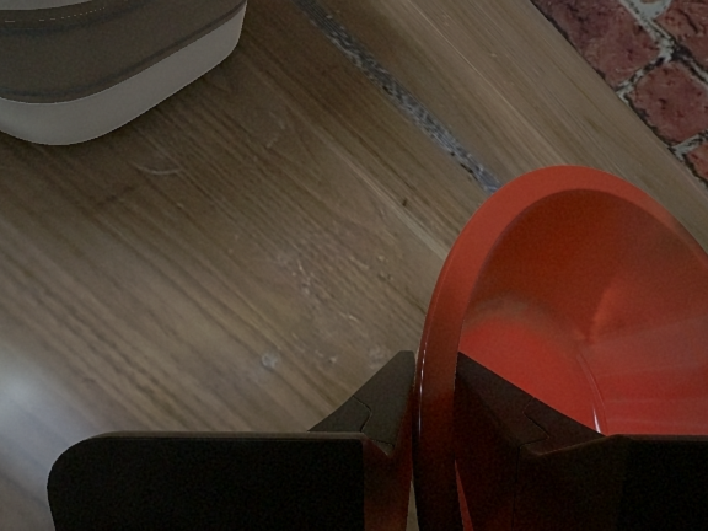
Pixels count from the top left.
Tell me the distance from the camera to the point at (574, 401). Answer: Around 6.6 in
What's the camera depth reading for the point at (159, 311)? Answer: Around 7.1 in
Estimate how far from the lens the point at (90, 482) is. Answer: Around 1.5 in
How far back from the lens is the point at (59, 414)? Answer: Around 6.1 in
I'd like to know which is nearer the camera: the point at (32, 157) or the point at (423, 71). Answer: The point at (32, 157)
What's the distance from my viewpoint to the point at (290, 184)? Answer: Around 8.9 in
In the actual world, the point at (59, 414) is how far from the point at (90, 482)? Answer: Around 5.9 in
